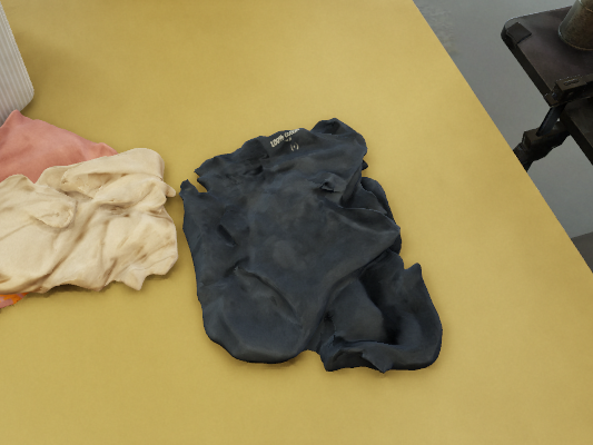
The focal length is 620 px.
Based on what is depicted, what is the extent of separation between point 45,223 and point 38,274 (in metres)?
0.057

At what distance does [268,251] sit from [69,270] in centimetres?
19.3

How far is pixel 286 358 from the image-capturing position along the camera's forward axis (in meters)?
0.558

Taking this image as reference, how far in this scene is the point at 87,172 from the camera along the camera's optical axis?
654 mm

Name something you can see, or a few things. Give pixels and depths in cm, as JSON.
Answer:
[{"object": "dark blue clothing", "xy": [292, 284], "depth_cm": 59.6}, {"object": "cream cloth", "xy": [92, 206], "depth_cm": 64.1}, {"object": "metal cup", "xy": [589, 30], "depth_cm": 78.9}]

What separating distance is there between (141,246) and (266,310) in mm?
145

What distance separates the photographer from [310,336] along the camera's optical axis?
571mm

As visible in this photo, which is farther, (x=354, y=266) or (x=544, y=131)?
(x=544, y=131)

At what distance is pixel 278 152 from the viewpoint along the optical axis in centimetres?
68.7

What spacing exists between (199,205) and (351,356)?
0.219 meters

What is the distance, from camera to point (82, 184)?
2.133 feet

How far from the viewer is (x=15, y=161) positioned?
26.67 inches

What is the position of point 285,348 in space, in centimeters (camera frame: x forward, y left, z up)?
(55.9, 1.0, -11.3)

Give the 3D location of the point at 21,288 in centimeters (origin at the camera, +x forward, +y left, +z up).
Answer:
(59.5, 26.4, -6.4)

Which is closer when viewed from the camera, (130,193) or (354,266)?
(354,266)

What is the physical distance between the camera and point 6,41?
26.09 inches

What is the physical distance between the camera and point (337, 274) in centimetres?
60.3
